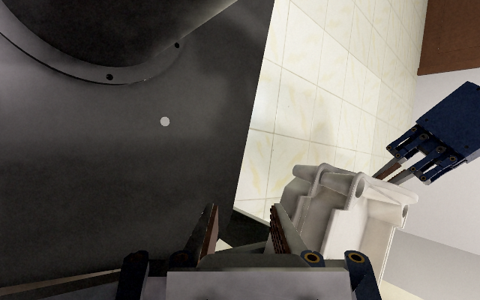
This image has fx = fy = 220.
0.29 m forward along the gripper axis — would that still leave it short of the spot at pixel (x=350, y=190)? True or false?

False

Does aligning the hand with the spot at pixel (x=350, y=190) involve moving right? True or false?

True

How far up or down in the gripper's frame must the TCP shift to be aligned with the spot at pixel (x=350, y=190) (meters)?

0.027 m down

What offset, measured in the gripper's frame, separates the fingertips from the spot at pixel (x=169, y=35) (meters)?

0.053 m to the left, 0.126 m up, 0.028 m forward

